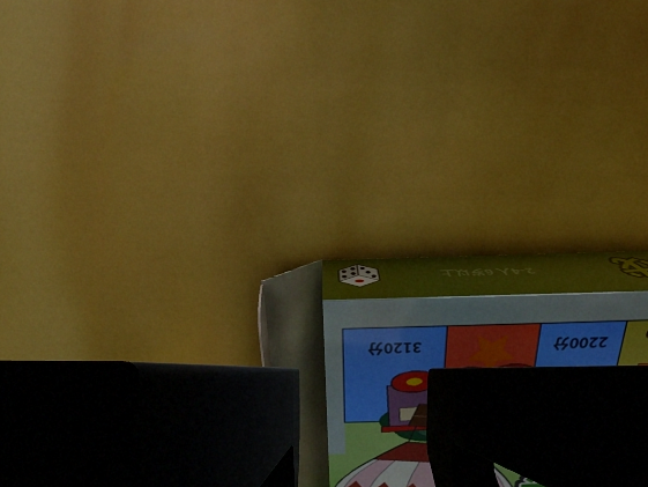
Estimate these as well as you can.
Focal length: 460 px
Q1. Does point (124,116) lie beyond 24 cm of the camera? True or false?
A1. false

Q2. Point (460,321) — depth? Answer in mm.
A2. 119 mm

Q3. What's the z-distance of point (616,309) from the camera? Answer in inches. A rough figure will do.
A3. 5 in

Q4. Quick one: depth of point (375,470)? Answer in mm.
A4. 139 mm

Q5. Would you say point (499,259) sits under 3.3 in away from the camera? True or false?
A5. false

